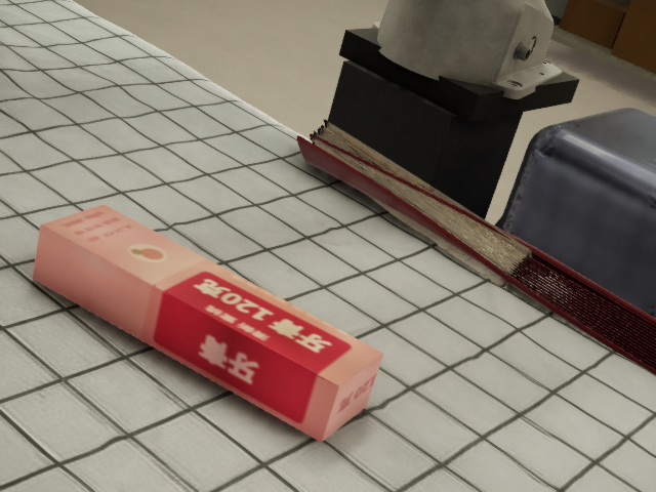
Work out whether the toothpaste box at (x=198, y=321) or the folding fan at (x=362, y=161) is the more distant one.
the folding fan

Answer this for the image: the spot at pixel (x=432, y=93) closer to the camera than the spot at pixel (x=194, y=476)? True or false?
false

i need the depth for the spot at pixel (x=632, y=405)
about 60.9 centimeters

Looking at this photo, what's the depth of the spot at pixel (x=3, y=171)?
about 66.9 centimeters

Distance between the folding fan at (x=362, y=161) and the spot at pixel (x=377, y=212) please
about 4.1 centimeters

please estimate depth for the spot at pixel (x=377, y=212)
about 75.4 centimeters

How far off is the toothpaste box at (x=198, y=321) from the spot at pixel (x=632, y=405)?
about 26.0 centimeters

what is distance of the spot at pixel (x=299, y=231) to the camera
about 70.0 centimeters

